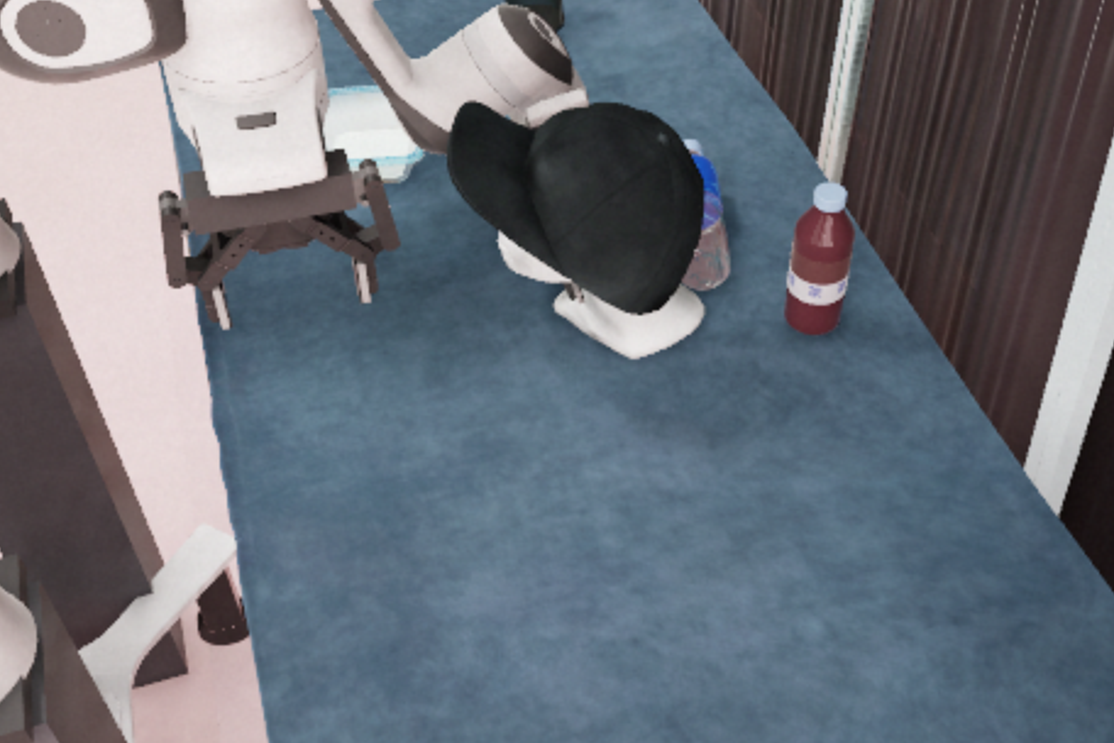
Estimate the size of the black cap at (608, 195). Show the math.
Actual span ≈ 24.7 cm
Opposite edges: (463, 105), (695, 250)
Span in pixels = √((695 − 463)² + (250 − 105)²) = 274 px
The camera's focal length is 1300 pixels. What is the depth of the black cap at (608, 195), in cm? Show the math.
Depth = focal length × actual span ÷ span in pixels = 1300 × 24.7 ÷ 274 = 117.2 cm
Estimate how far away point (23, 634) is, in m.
1.017
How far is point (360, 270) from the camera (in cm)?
86.7
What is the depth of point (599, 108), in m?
1.120
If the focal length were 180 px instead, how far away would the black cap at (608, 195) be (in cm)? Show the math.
Depth = focal length × actual span ÷ span in pixels = 180 × 24.7 ÷ 274 = 16.2 cm
